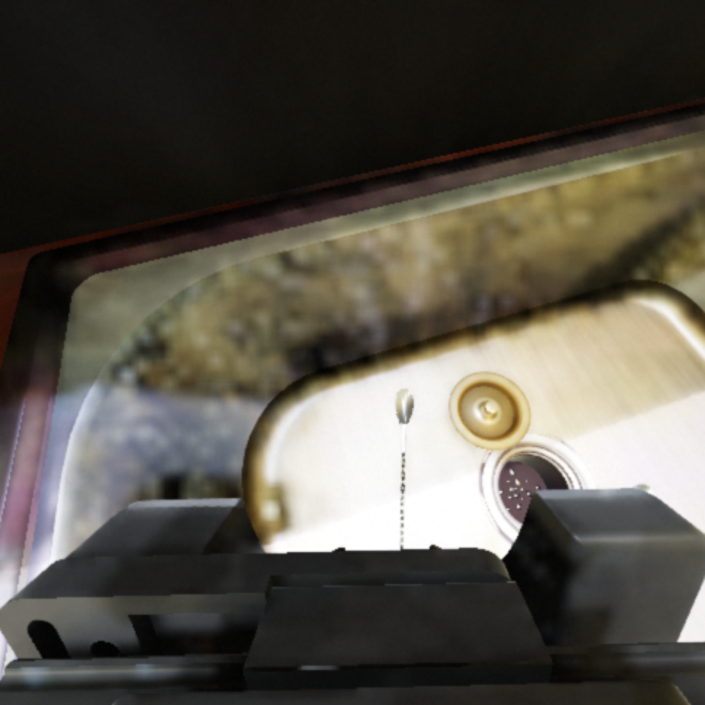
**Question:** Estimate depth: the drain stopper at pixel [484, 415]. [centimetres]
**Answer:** The drain stopper at pixel [484, 415] sits about 27.5 centimetres away.

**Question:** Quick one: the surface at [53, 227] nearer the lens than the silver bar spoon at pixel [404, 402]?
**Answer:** Yes.

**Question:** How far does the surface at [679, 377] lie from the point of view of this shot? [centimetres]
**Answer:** Close to 26.9 centimetres.

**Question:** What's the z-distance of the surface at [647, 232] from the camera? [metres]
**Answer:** About 0.247 metres from the camera.

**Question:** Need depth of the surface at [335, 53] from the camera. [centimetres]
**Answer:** About 16.1 centimetres from the camera.

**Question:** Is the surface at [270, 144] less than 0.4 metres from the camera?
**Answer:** Yes.

